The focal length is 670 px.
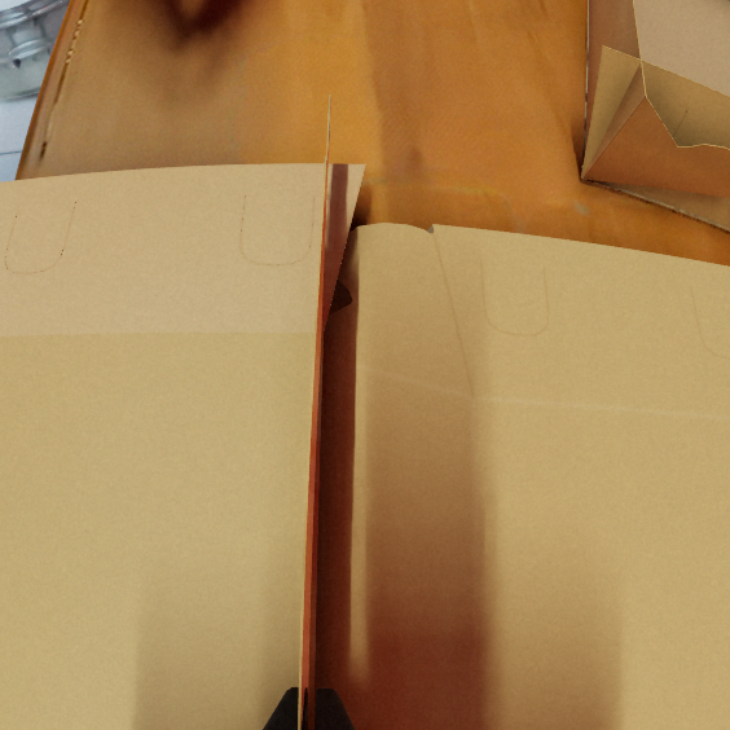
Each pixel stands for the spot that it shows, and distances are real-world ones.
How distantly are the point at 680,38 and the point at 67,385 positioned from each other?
0.915 ft

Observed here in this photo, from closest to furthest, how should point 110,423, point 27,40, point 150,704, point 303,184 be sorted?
point 150,704 < point 110,423 < point 303,184 < point 27,40

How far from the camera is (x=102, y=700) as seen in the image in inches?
4.74

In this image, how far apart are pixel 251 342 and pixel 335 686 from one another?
0.080 meters

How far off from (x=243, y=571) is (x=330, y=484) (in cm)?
3.0

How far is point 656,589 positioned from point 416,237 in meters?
0.111

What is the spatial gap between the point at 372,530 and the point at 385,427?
0.025 metres

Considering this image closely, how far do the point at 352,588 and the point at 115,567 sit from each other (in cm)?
5.2

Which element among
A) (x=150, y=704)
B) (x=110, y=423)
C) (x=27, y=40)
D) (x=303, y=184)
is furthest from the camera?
(x=27, y=40)

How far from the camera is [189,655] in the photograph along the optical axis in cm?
12.6

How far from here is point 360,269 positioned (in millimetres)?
176

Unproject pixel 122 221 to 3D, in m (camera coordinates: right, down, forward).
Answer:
(-0.064, -0.039, 0.168)

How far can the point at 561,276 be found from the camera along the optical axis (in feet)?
0.594

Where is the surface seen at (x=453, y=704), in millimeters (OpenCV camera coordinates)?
(20, 75, 134)

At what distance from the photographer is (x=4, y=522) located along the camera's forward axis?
0.135 metres

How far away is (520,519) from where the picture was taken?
0.499 ft

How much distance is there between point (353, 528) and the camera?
0.148 metres

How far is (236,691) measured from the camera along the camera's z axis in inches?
4.85

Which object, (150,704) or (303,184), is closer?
(150,704)

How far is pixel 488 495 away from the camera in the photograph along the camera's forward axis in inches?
6.06

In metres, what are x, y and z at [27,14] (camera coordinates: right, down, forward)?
(-0.610, -0.668, 1.026)

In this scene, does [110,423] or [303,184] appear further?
[303,184]
